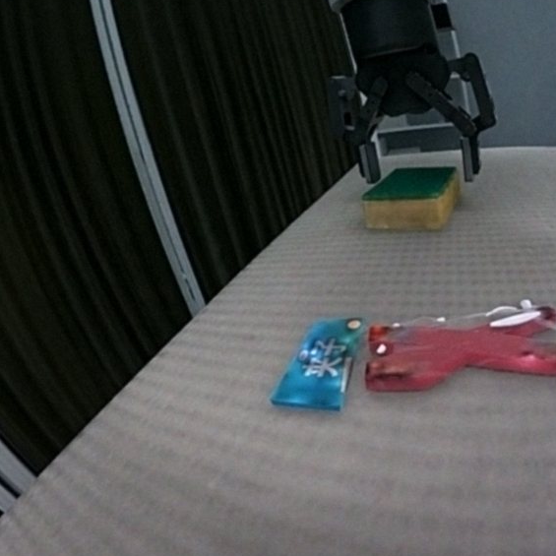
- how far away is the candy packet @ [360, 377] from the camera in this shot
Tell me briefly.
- 132mm, roughly.
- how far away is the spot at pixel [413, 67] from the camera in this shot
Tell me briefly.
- 221mm, roughly.
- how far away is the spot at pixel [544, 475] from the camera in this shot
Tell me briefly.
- 74mm, roughly.
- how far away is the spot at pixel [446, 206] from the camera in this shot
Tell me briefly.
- 254mm, roughly.
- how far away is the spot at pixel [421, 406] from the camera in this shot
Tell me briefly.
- 118mm, roughly.
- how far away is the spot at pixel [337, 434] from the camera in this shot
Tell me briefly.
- 119mm, roughly.
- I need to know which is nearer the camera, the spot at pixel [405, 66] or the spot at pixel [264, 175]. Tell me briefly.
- the spot at pixel [405, 66]
